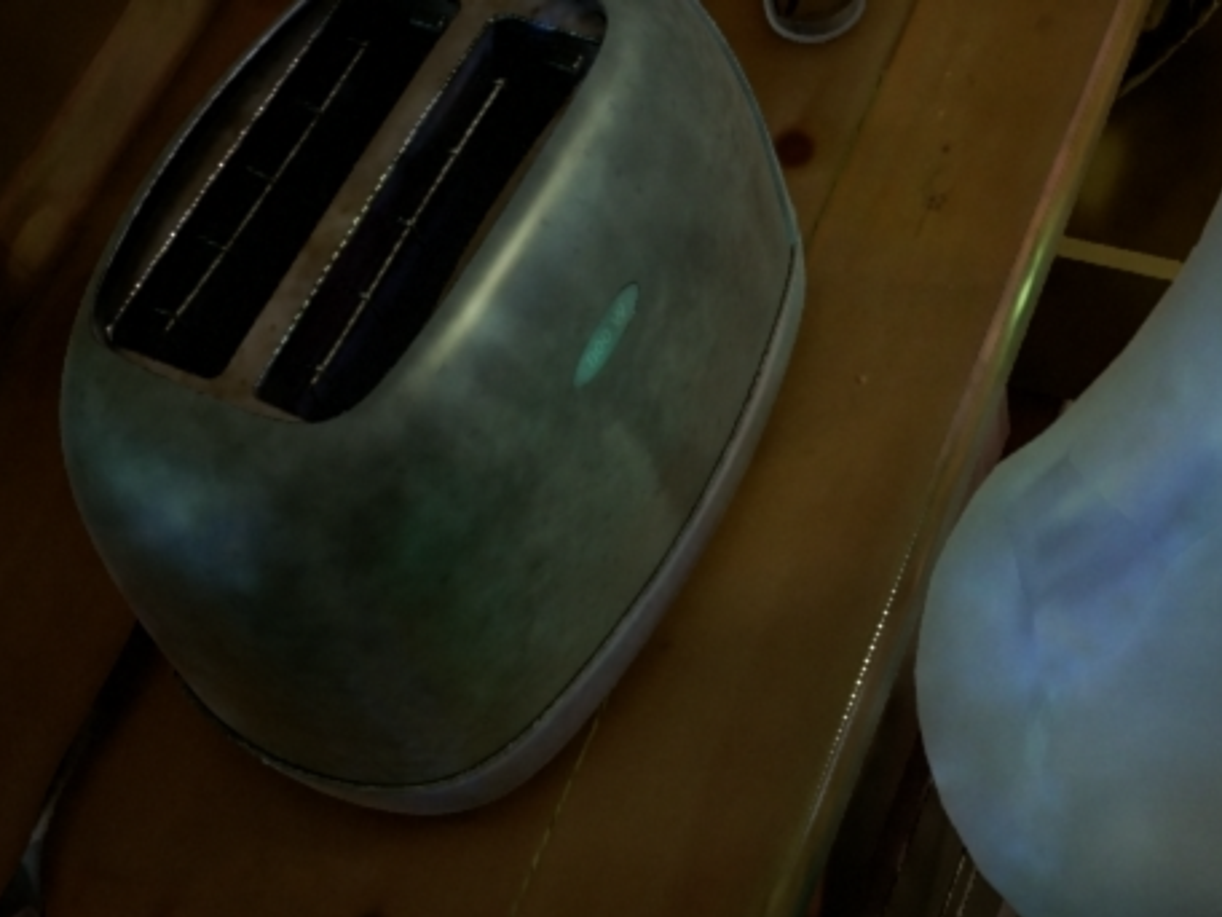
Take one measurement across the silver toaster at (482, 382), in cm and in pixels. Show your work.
Real span ≈ 21.5 cm
Endpoints: (144, 179), (718, 524)
Apparent span = √((718 - 144)² + (524 - 179)²) = 670 px
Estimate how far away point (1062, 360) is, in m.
0.897
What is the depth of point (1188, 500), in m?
0.285
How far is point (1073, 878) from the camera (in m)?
0.301
